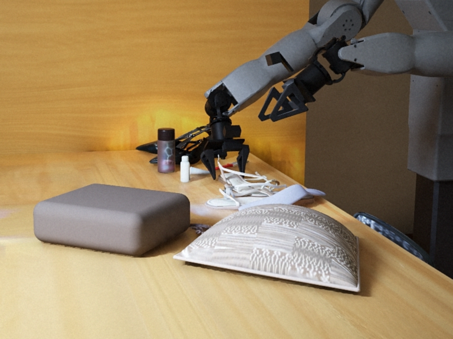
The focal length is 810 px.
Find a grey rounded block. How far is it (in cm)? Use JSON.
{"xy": [128, 210], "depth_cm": 151.4}
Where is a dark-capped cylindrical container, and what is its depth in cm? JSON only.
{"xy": [163, 165], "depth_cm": 225.4}
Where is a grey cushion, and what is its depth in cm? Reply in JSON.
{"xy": [318, 242], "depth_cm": 139.6}
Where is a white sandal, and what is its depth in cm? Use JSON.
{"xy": [233, 180], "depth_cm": 210.9}
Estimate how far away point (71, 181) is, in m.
2.146
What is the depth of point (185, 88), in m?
2.636
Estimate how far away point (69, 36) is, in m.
2.511
